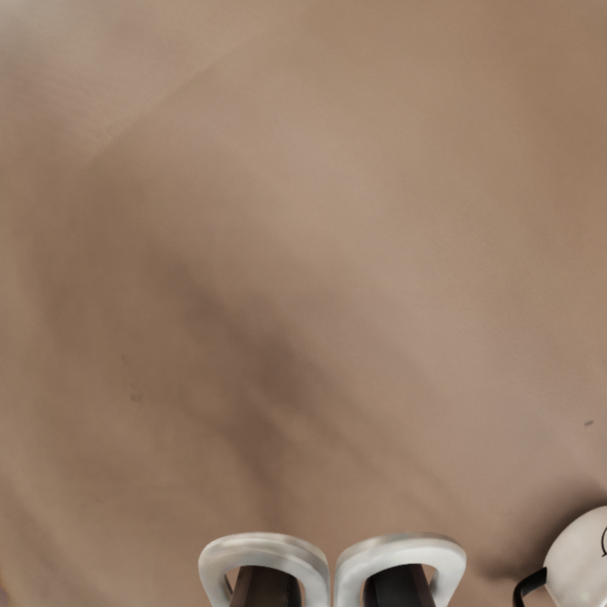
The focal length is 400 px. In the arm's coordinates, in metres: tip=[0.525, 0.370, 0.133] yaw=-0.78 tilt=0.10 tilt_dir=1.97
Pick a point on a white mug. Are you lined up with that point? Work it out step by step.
White mug: pixel (603, 592)
Going straight down, the gripper lands at: (348, 444)
Gap right in the image ~ 0.153 m
Gap up in the image ~ -0.078 m
Image right, in the arm's axes = (cos(yaw), sin(yaw)) = (cos(-0.78), sin(-0.78)) = (0.711, -0.703)
Image up, in the arm's axes = (-sin(yaw), cos(yaw)) = (0.703, 0.711)
Move = gap right * image right + gap up * image up = 0.153 * (0.711, -0.703) + (-0.078) * (0.703, 0.711) = (0.054, -0.163) m
Target = tip + move = (0.525, 0.370) + (0.054, -0.163) = (0.579, 0.207) m
Length of the move = sqrt(0.054**2 + (-0.163)**2) = 0.172 m
Lined up (within 0.02 m)? 0.172 >= 0.02, so no
